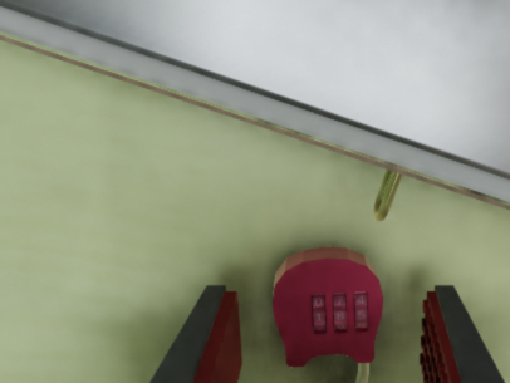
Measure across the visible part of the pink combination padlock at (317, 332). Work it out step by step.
Real size ≈ 2.7 cm
Edge pixels: (279, 332), (376, 332)
Size in pixels = 376 - 279 = 97 px
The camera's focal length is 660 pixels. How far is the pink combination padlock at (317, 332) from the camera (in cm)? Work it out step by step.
Distance from the camera = focal length * real size / size in pixels = 660 * 2.7 / 97 = 18.4 cm
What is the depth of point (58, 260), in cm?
18.6
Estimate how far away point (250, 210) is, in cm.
18.6
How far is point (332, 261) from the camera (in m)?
0.176
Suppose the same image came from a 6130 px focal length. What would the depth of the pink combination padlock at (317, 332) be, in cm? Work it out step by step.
Distance from the camera = focal length * real size / size in pixels = 6130 * 2.7 / 97 = 170.6 cm
